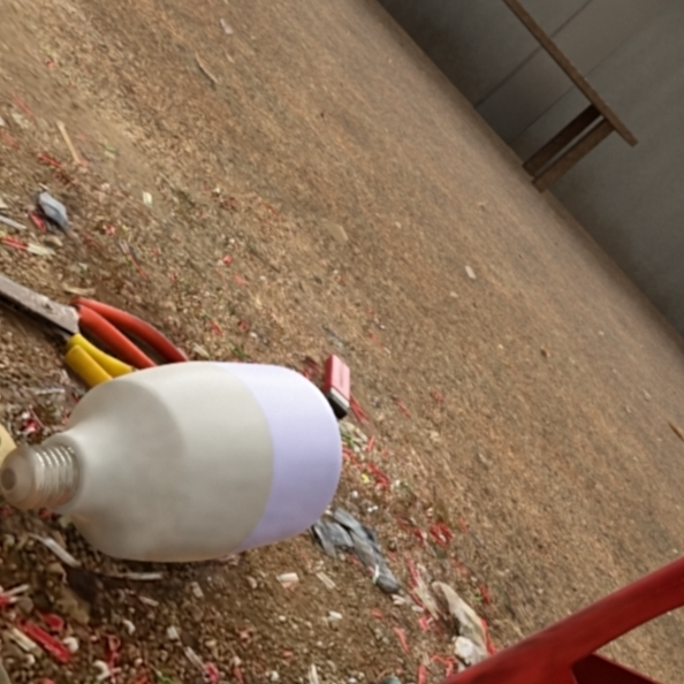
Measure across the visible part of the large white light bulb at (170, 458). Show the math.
Real size ~ 8.8 cm
Endpoints: (170, 365), (170, 561)
Size in the image = 561 - 365 = 196 px
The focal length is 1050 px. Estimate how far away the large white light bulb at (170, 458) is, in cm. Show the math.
Distance = focal length * real size / size in the image = 1050 * 8.8 / 196 = 47.1 cm
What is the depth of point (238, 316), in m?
0.819
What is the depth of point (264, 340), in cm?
82.8
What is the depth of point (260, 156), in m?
1.212
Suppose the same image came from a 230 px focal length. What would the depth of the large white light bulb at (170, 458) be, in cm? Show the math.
Distance = focal length * real size / size in the image = 230 * 8.8 / 196 = 10.3 cm
